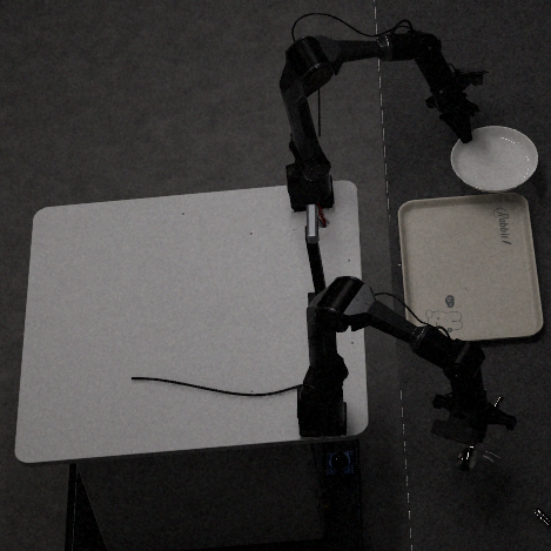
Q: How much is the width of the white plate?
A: 0.6 ft
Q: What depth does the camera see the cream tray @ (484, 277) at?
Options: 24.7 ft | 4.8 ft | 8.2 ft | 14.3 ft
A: 14.3 ft
